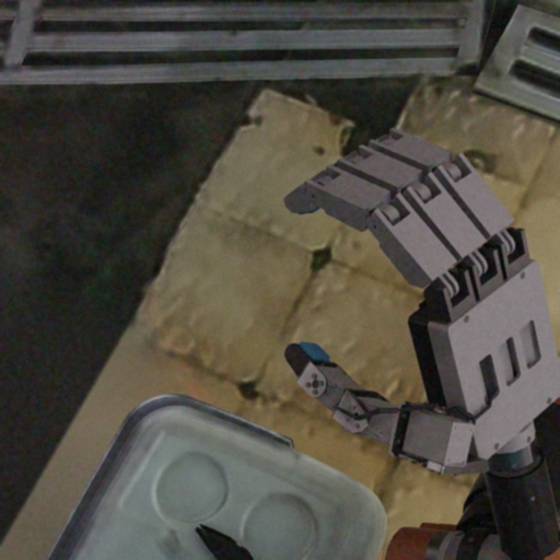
- How much extra distance from the camera does the grey drain grate @ 9,55 have compared with the black pliers @ 213,544? Answer in metres. Return JSON.
- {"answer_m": 1.5}
- How much extra distance from the camera does the surface at 212,305 have compared with the surface at 271,440? Answer in metres. Return JSON.
- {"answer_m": 1.2}
- How far back from the lens is the surface at 26,265? Answer in metres. Return JSON.
- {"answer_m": 2.6}
- How far does the surface at 168,307 lie from the point of view of this shot? Answer in metres. Return JSON.
- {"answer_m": 2.5}
- Estimate the camera's range to the surface at 23,373. Answer in metres. Return JSON.
- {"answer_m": 2.5}
- how far away is the surface at 271,440 from the grey drain grate @ 9,55
Answer in metres. Return JSON.
- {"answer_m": 1.6}
- Estimate how far from the lens the surface at 90,205 is. Answer in metres. Return JSON.
- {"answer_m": 2.6}
- Give the 3D distance separating the surface at 212,305 and the surface at 90,205. Answer in metres. Return JSON.
- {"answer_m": 0.3}
